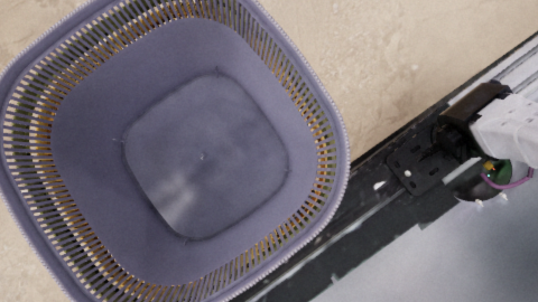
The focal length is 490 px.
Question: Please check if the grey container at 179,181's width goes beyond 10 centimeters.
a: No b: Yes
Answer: b

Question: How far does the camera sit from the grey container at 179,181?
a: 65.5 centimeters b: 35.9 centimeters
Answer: a

